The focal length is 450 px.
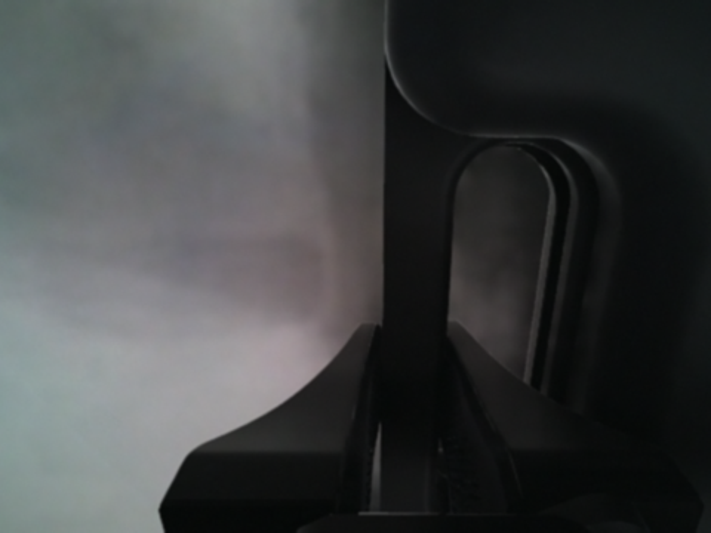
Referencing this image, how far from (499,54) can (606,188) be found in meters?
0.034

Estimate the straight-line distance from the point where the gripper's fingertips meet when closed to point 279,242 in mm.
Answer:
47

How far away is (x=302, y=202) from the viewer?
0.125 m

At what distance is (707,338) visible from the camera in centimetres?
6.4

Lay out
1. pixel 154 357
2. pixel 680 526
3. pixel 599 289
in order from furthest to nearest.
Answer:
pixel 154 357
pixel 599 289
pixel 680 526

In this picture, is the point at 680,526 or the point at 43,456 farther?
the point at 43,456

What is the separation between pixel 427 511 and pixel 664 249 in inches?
3.21

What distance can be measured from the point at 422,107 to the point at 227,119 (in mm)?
71

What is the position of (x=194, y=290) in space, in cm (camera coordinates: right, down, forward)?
(-4.8, 0.7, 13.8)

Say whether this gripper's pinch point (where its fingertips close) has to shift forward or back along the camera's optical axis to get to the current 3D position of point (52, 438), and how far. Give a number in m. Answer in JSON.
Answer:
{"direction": "forward", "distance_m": 0.043}

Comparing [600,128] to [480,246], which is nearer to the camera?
[600,128]

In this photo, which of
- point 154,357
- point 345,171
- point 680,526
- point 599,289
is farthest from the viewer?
point 154,357

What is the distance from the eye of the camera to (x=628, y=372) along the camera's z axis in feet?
0.235

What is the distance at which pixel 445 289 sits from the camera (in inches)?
3.50

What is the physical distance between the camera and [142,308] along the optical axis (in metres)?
0.142

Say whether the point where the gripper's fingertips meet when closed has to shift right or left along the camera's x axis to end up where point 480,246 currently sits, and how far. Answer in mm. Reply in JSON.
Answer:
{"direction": "right", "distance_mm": 20}

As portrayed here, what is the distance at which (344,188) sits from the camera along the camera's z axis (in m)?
0.122

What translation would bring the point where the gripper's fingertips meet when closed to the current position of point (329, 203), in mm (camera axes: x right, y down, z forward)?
(-22, -40, 1)

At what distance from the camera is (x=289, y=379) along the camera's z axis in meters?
0.146

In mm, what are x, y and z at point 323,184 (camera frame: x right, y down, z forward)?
(-8, -22, 122)

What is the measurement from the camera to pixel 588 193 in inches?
3.09

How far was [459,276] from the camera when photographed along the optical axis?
12.7 centimetres

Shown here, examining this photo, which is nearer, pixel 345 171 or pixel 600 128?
pixel 600 128

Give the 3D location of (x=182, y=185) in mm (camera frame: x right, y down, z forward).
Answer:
(-47, -22, 127)

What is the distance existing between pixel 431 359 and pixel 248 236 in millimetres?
65

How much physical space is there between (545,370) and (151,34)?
0.407 feet

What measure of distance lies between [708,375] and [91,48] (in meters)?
0.149
